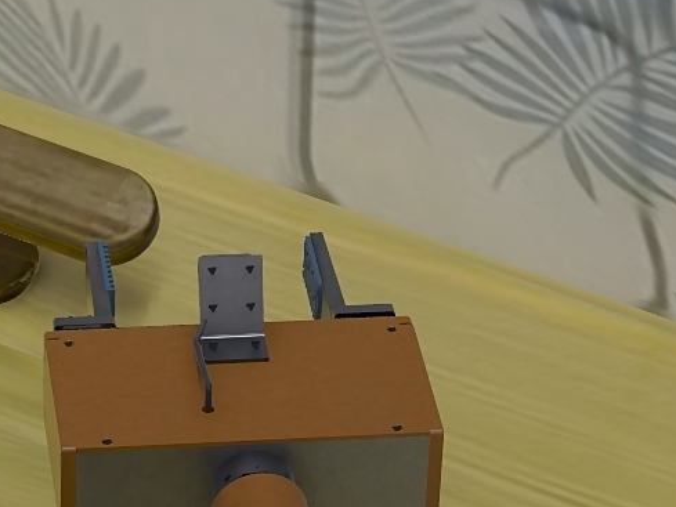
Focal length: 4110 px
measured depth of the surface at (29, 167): 198 cm.
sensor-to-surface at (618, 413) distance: 198 cm.
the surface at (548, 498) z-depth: 194 cm.
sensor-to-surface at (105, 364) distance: 172 cm.
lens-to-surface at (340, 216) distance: 207 cm.
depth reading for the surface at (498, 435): 197 cm.
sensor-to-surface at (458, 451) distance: 196 cm.
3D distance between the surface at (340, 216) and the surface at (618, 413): 19 cm.
